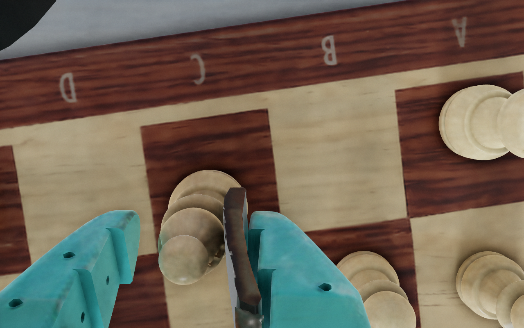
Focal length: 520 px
Query: What is the depth gap between the gripper fingertips and the white rook, along the approach direction only?
Result: About 25 mm
Query: Check whether the white rook lies right of the TCP. Write 1 for yes and 0 for no.
Result: 1
